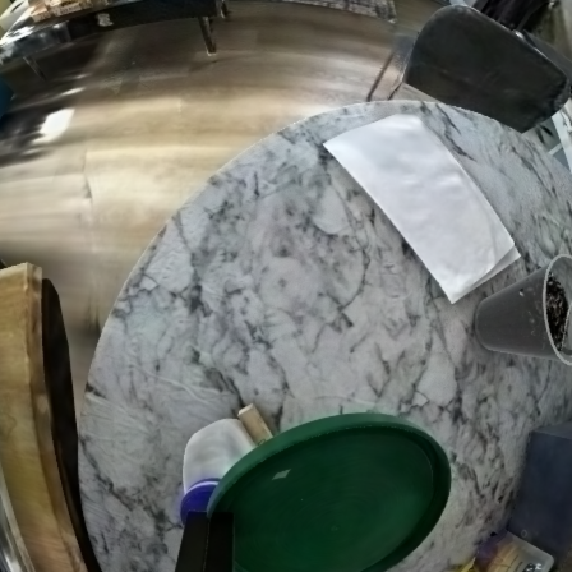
**How far laterally do the gripper fingers have to travel to be aligned with the white rectangular sheet located at (388, 175)? Report lengths in centimetres.**
Measured left/right from the fingertips, the white rectangular sheet located at (388, 175) sits 17.2 cm to the right.

**How far forward, along the gripper's axis, is the flat packet located at (493, 552) from the tips of the jaws? Report lengths in centimetres.**
Ignoring sideways offset, the flat packet located at (493, 552) is ahead of the fingertips along the approach axis by 9.5 cm.

**How far is the grey cup located at (558, 328) from me, looking through this camera? Report lengths in centimetres.**
In camera coordinates, the grey cup located at (558, 328) has a depth of 18.4 cm.

